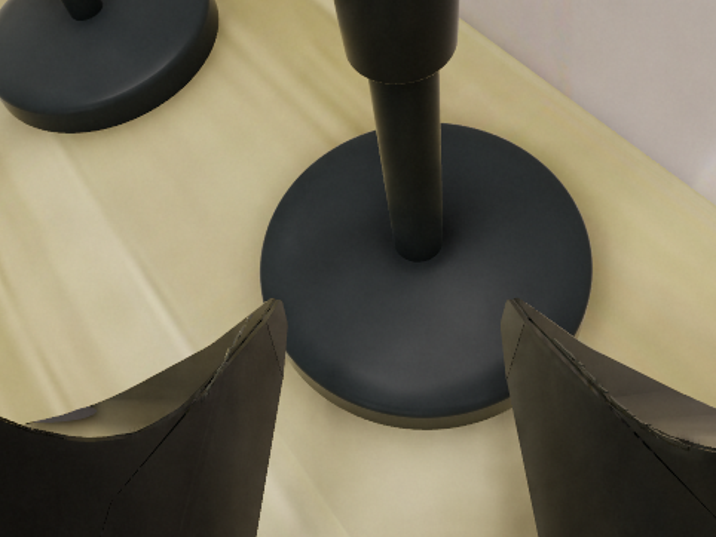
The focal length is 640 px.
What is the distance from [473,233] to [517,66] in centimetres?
9.8

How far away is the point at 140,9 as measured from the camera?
0.944ft

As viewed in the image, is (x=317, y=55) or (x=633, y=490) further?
(x=317, y=55)

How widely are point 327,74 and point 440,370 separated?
0.150m

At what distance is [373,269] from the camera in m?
0.212

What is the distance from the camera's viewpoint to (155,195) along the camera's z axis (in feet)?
0.865

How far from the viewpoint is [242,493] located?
11.9cm

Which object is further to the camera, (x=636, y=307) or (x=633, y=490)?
(x=636, y=307)

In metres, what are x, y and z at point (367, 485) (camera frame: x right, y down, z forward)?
(0.003, 0.067, 0.203)

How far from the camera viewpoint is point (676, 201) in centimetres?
23.3

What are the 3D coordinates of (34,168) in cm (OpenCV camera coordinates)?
(-14.4, -4.5, 27.9)

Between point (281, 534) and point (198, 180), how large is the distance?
0.142 metres

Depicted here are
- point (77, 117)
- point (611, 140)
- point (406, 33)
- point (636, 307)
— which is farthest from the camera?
point (77, 117)

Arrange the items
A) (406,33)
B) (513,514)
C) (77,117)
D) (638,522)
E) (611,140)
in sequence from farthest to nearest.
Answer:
1. (77,117)
2. (611,140)
3. (513,514)
4. (406,33)
5. (638,522)

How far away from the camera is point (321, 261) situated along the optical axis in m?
0.218

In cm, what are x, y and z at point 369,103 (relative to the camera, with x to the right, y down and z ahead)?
(0.5, -7.1, 27.1)

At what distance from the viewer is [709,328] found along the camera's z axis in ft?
0.694

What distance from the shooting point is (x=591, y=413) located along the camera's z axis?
94 mm

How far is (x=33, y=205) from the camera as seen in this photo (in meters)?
0.270

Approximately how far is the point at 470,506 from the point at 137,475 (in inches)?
5.72

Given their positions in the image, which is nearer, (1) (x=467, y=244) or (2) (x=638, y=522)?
(2) (x=638, y=522)

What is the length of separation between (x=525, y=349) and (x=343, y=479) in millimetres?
97

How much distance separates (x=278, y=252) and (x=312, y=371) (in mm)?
45
